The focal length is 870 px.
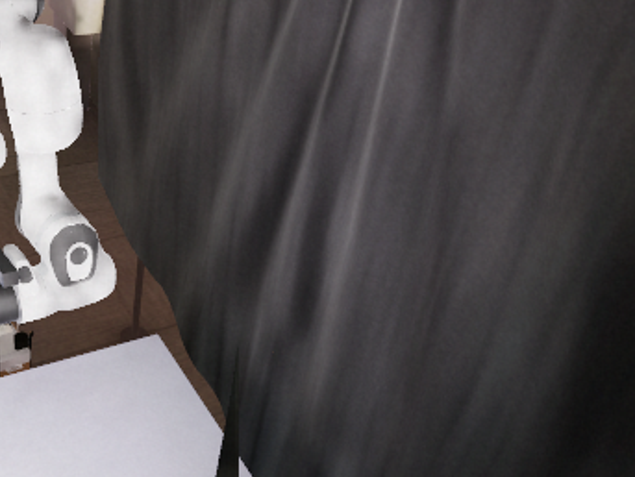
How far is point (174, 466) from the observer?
145.2 cm

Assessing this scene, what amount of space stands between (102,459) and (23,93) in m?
0.622

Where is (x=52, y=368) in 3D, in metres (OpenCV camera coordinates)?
(-0.489, 0.241, 1.570)

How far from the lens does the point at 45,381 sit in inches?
60.72

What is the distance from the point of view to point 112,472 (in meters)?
1.417

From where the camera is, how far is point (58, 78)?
1.223 m

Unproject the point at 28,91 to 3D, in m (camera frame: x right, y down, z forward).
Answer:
(-0.413, -0.210, 1.214)

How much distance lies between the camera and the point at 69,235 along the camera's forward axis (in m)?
1.373

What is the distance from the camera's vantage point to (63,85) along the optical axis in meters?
1.234

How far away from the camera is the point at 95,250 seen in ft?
4.623

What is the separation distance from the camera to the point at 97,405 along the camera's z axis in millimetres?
1523

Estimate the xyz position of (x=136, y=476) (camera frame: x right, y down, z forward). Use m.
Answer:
(-0.302, 0.395, 1.421)

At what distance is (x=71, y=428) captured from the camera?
4.829 feet
